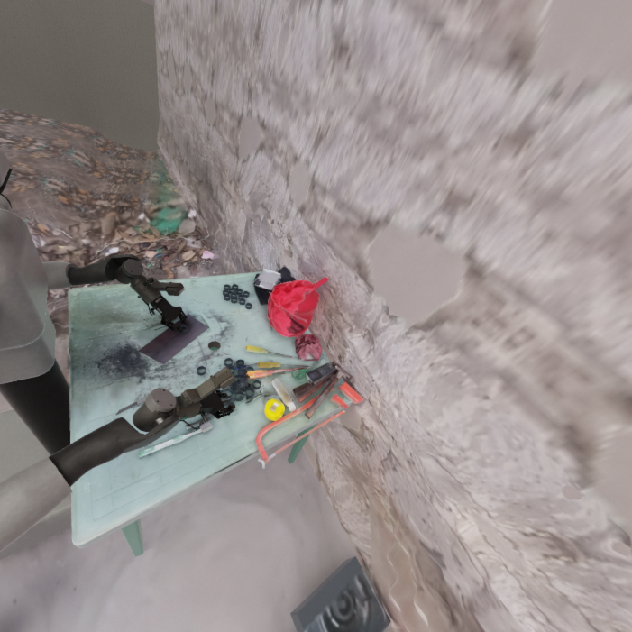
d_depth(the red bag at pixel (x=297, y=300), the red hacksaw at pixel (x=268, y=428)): 167 millimeters
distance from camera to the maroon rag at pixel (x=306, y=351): 1124 millimeters
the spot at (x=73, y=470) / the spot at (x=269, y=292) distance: 879 millimeters
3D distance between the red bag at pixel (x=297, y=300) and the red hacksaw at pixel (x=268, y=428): 459 millimeters
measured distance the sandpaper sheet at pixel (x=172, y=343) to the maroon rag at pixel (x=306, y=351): 506 millimeters
